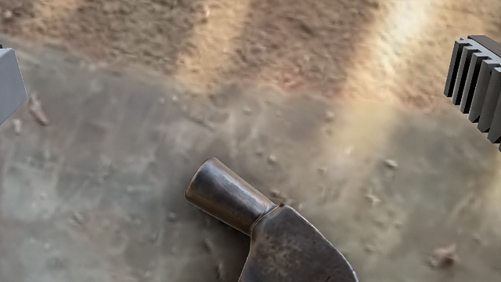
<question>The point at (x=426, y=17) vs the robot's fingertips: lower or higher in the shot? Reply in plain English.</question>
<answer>The point at (x=426, y=17) is higher in the shot.</answer>
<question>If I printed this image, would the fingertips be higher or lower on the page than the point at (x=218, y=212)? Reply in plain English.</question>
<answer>In the image, the fingertips appear higher than the point at (x=218, y=212).</answer>
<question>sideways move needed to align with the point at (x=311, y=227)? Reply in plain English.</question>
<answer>Estimate: 1.3 inches to the right.</answer>
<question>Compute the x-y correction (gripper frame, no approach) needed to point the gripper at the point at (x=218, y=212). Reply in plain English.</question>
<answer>It's 0.4 inches to the left and 4.2 inches down.</answer>
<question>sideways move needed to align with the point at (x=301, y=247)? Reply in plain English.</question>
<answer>Estimate: 1.1 inches to the right.</answer>
